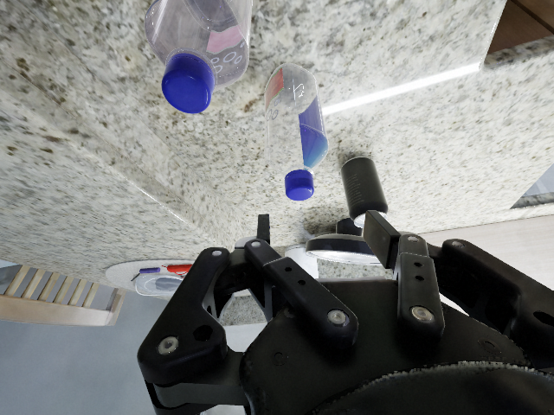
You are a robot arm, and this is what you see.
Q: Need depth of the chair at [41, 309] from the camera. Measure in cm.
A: 76.6
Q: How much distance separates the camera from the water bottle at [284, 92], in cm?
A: 27.0
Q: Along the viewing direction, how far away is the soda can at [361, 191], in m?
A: 0.409
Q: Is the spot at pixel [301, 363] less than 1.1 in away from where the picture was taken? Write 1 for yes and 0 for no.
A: 0
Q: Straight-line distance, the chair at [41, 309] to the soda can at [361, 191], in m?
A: 1.018
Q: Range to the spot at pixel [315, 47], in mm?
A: 291
